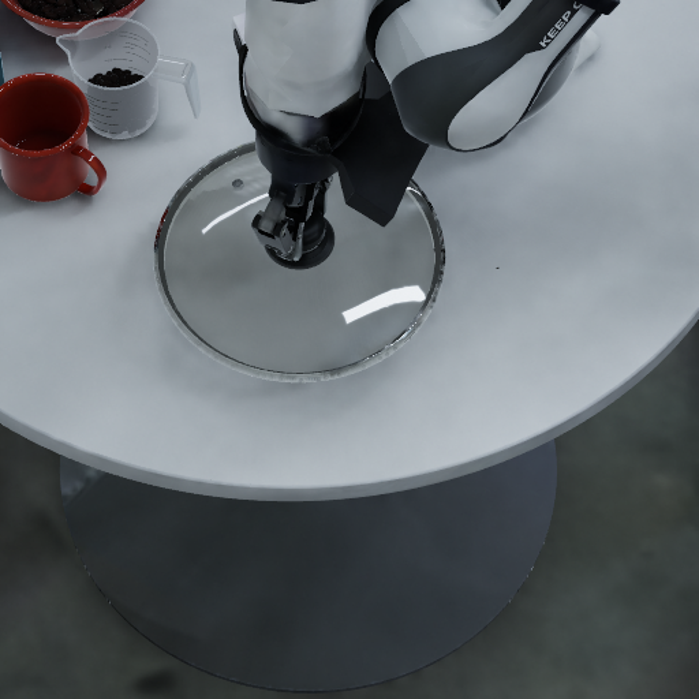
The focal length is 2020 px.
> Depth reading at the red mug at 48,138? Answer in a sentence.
That's 184 centimeters.
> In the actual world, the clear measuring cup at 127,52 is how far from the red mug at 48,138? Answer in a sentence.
I get 11 centimeters.
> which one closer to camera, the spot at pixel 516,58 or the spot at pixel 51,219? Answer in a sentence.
The spot at pixel 516,58 is nearer the lens.
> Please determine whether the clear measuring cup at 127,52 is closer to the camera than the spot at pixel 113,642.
yes
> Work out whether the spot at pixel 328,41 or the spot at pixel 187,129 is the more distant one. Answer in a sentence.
The spot at pixel 187,129 is the more distant one.
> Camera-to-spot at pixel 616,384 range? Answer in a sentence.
The depth is 173 centimeters.
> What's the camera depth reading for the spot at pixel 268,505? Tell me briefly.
About 245 centimeters from the camera.
